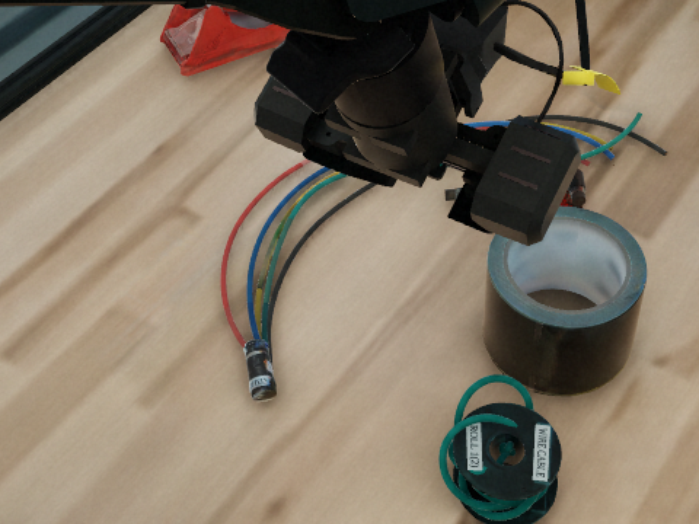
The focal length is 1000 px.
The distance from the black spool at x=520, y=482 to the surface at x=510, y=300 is 114 millimetres.
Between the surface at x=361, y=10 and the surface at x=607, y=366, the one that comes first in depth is the surface at x=361, y=10.
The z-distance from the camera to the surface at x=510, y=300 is 634 millimetres.
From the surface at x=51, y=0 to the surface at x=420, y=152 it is 236 millimetres.
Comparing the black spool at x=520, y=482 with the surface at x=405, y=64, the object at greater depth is the black spool at x=520, y=482.
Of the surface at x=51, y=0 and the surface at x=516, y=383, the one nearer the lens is the surface at x=51, y=0.
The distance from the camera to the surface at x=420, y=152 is 519 millimetres.
